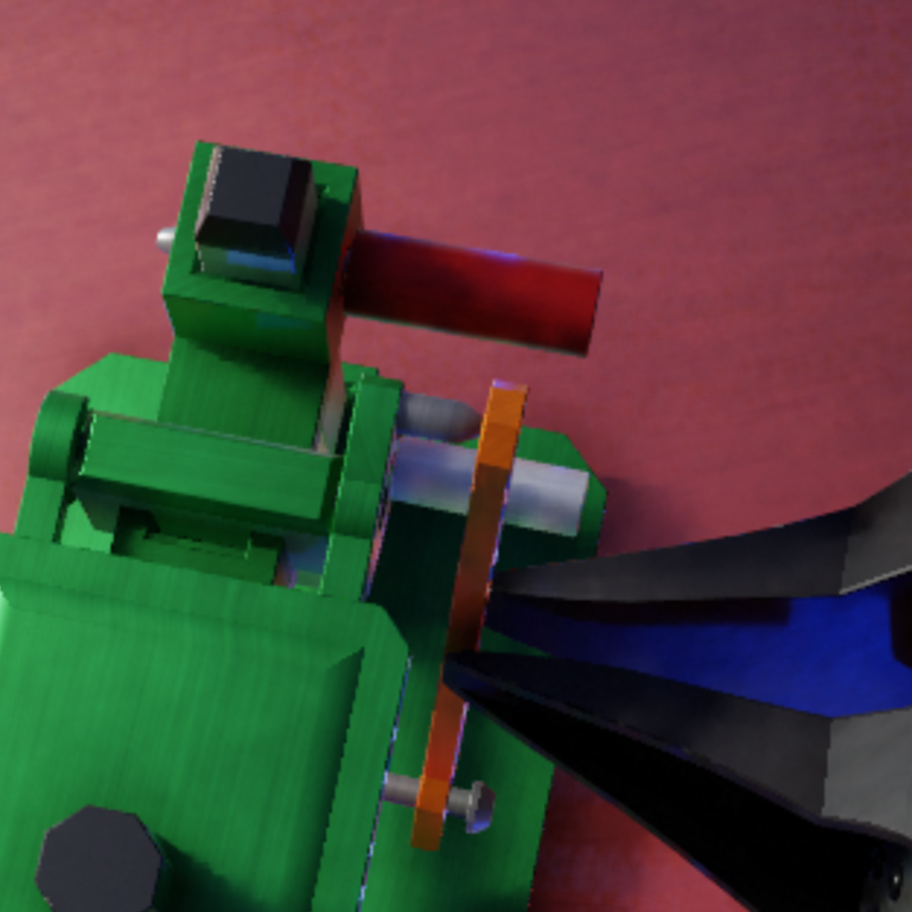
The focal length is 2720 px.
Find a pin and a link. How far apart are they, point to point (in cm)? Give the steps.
Pin: at (543, 289), depth ~ 38.8 cm
Link: at (476, 592), depth ~ 40.0 cm
Gap across the image ~ 4.4 cm
Depth gap = 40.0 - 38.8 = 1.2 cm
Distance = sqrt(gap across the image**2 + depth gap**2) = sqrt(4.4**2 + 1.2**2) = 4.6 cm
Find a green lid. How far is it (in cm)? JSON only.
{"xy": [214, 890], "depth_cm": 36.5}
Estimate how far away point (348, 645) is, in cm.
37.3
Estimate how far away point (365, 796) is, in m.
0.368
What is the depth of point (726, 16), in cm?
55.6
